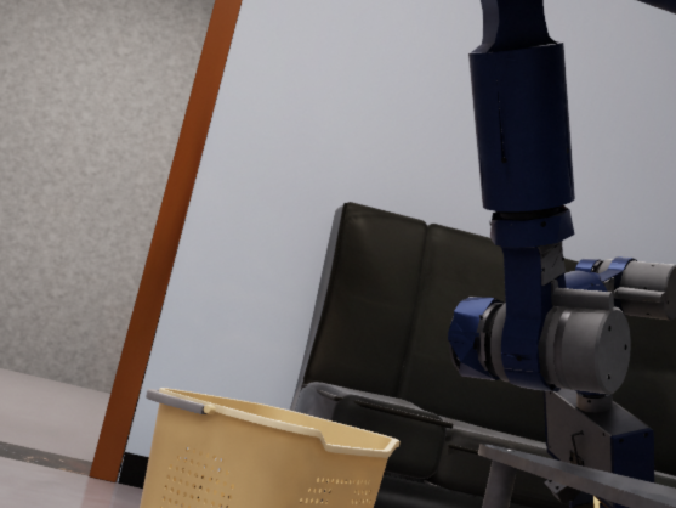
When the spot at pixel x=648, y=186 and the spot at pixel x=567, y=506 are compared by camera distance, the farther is the spot at pixel x=648, y=186.
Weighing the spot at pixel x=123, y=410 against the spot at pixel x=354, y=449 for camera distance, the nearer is the spot at pixel x=354, y=449.
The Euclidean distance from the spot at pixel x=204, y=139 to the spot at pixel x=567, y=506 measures 1.31 m.
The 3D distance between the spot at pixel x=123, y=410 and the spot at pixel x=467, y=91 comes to 1.26 m.
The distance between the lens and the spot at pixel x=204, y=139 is 2.73 m.
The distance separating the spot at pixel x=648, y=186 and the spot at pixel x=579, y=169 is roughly 0.21 m.
